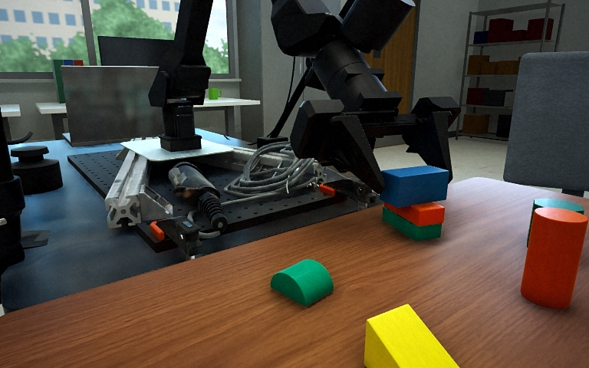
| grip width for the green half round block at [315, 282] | 0.035 m |
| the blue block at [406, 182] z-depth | 0.345 m |
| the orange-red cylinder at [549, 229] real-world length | 0.065 m |
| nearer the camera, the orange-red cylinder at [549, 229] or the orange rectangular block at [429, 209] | the orange-red cylinder |
